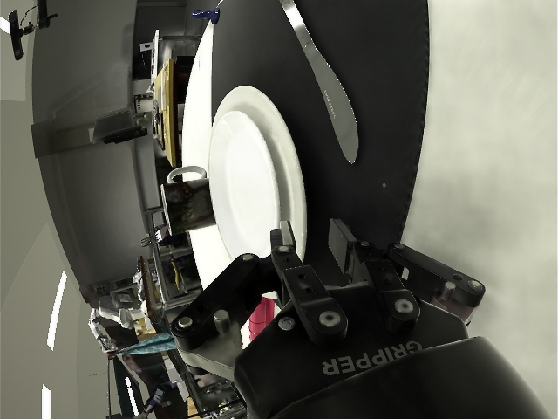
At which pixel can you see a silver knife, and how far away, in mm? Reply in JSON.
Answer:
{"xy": [323, 75], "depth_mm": 152}

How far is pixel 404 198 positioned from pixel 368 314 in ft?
0.256

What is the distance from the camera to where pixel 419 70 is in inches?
3.79

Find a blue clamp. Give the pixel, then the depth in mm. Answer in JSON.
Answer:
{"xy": [209, 14], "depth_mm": 291}

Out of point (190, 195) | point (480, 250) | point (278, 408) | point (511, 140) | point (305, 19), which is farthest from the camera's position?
point (190, 195)

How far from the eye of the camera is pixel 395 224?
5.28 inches

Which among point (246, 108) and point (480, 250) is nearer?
point (480, 250)

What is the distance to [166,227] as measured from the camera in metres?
0.401

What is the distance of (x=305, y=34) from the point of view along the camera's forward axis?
0.501 ft

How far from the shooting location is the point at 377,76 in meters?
0.120

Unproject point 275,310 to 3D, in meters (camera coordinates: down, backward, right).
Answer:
(0.144, -0.323, -0.006)

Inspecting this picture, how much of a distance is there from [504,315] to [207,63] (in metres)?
0.517

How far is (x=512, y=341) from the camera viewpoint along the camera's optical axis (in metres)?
0.070

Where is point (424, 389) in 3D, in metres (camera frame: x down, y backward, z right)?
(0.028, -0.025, 0.023)

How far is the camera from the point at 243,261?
0.110 metres

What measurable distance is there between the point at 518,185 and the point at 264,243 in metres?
0.232

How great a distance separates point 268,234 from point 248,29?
0.244 meters

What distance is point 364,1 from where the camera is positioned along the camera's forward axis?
0.106 meters

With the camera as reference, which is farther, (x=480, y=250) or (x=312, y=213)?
(x=312, y=213)

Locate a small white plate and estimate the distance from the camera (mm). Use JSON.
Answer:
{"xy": [246, 223], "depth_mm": 296}
